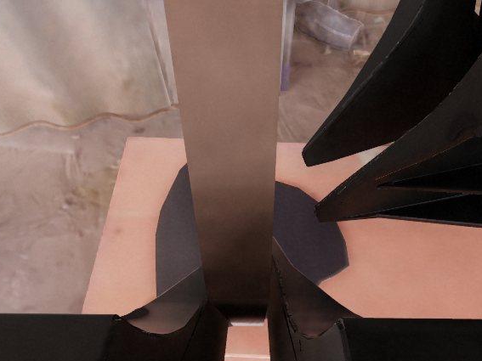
- Tell me the along-axis distance from the gripper's tips to the plastic bottle. Measure in metres.
= 0.415
- In order to align with the plastic bottle, should the arm translate left or right?
= right
